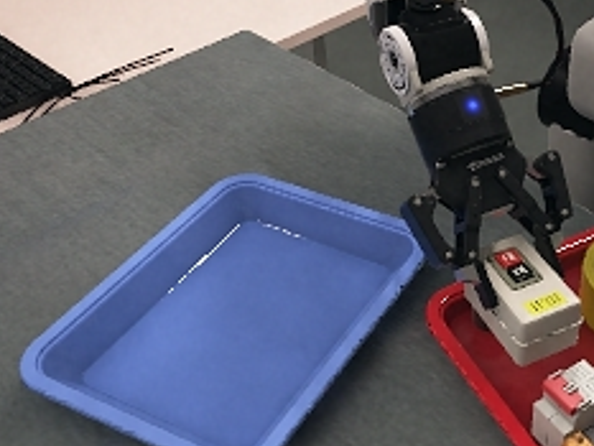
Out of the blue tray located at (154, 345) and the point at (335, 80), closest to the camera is the blue tray located at (154, 345).
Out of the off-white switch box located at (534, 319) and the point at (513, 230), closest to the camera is the off-white switch box located at (534, 319).
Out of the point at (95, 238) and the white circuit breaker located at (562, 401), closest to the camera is the white circuit breaker located at (562, 401).
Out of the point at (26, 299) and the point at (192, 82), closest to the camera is the point at (26, 299).
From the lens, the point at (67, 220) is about 1.01 meters away.
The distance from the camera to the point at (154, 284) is 0.89 meters.
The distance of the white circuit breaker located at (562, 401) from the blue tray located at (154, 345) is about 0.38 meters.
